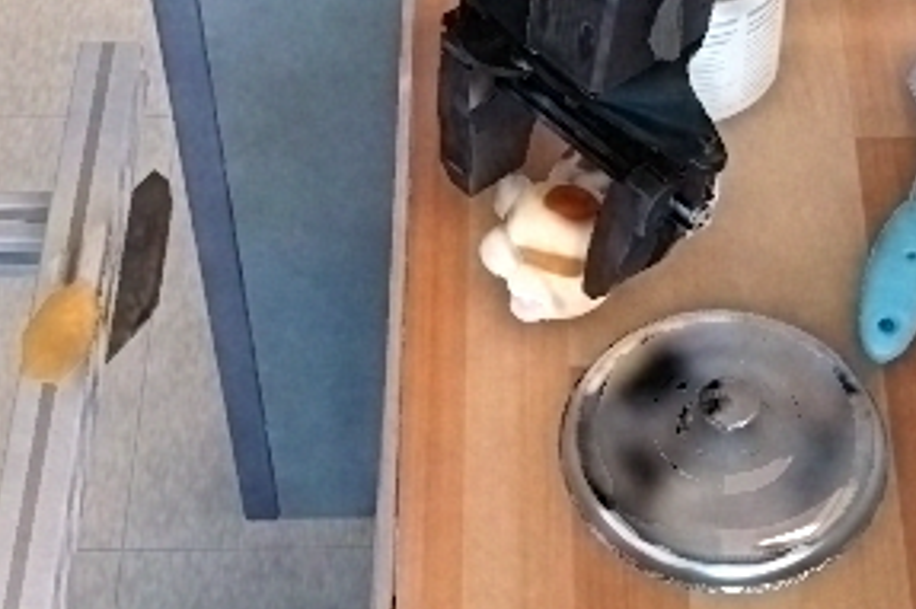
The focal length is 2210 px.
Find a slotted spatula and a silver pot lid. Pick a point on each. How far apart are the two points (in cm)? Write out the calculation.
Slotted spatula: pixel (911, 234), depth ≈ 63.8 cm
Silver pot lid: pixel (719, 425), depth ≈ 58.8 cm
Offset across the image ≈ 7.7 cm
Depth offset = 63.8 - 58.8 = 5.0 cm
Total distance = √(offset across the image² + depth offset²) = √(7.7² + 5.0²) = 9.2 cm
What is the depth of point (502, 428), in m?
0.613
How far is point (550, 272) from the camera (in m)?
0.620
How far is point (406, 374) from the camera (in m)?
0.624
